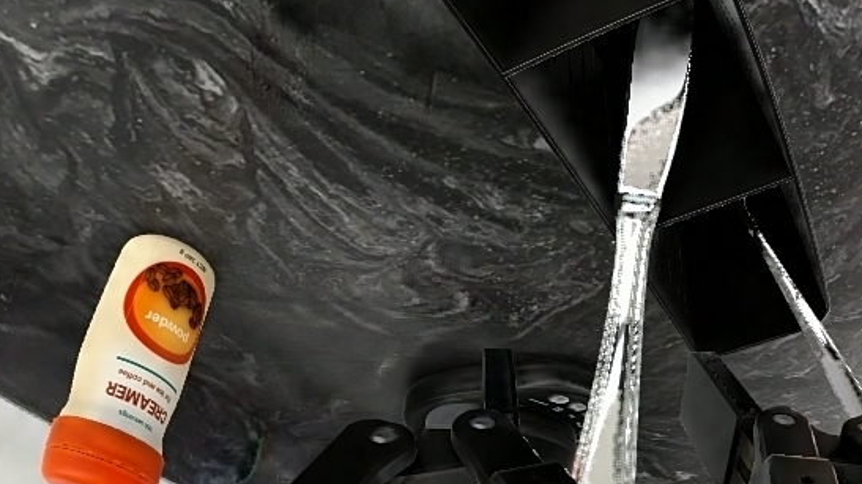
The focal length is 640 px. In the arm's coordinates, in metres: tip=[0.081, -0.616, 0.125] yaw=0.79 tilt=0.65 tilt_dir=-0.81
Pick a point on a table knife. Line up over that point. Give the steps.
Table knife: pixel (639, 160)
Spot straight below the gripper: (585, 180)
Offset right in the image ≈ 0.013 m
Offset up in the image ≈ 0.020 m
Image right, in the arm's axes = (cos(yaw), sin(yaw)) = (cos(0.79), sin(0.79)) = (0.704, 0.710)
Image up, in the arm's axes = (-sin(yaw), cos(yaw)) = (-0.710, 0.704)
Move = offset right × image right + offset up × image up = 0.013 × (0.704, 0.710) + 0.020 × (-0.710, 0.704) = (-0.005, 0.023) m
Target = tip + move = (0.081, -0.616) + (-0.005, 0.023) = (0.076, -0.593) m
Length of the move = √((-0.005)² + 0.023²) = 0.024 m
Lined up before moving (within 0.02 m)? 0.024 ≥ 0.02, so no
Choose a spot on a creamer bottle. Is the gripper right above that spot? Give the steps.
Creamer bottle: pixel (122, 393)
Spot straight below the gripper: (585, 180)
Offset right in the image ≈ -0.236 m
Offset up in the image ≈ -0.157 m
Image right, in the arm's axes = (cos(yaw), sin(yaw)) = (cos(0.79), sin(0.79)) = (0.704, 0.710)
Image up, in the arm's axes = (-sin(yaw), cos(yaw)) = (-0.710, 0.704)
Move = offset right × image right + offset up × image up = -0.236 × (0.704, 0.710) + (-0.157) × (-0.710, 0.704) = (-0.055, -0.278) m
Target = tip + move = (0.081, -0.616) + (-0.055, -0.278) = (0.026, -0.894) m
Length of the move = √((-0.055)² + (-0.278)²) = 0.283 m
Lined up (within 0.02 m)? 0.283 ≥ 0.02, so no
